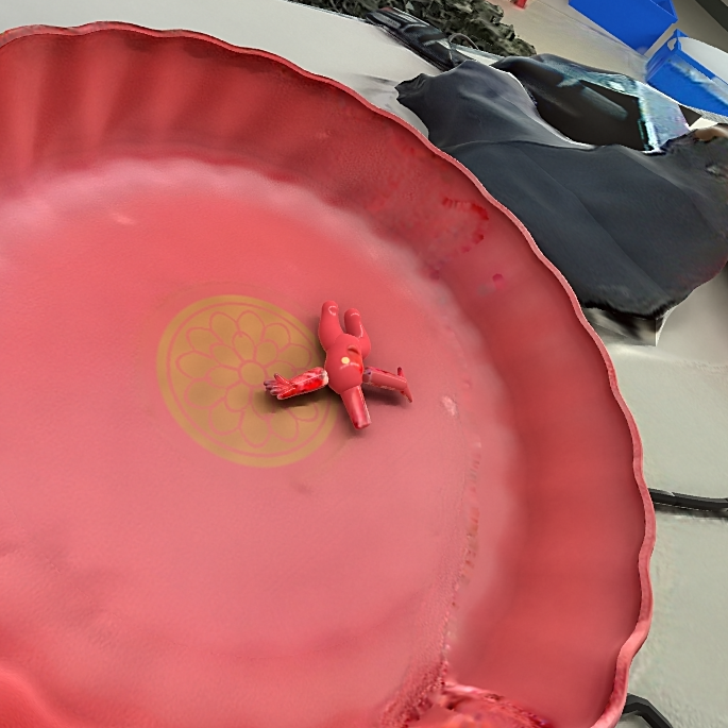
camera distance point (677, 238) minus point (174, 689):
0.200m.
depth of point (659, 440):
0.317m.
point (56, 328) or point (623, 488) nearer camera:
Point (56, 328).
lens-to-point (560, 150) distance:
0.342m.
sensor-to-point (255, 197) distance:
0.256m.
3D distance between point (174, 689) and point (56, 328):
0.105m.
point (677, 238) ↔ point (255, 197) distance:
0.241m.
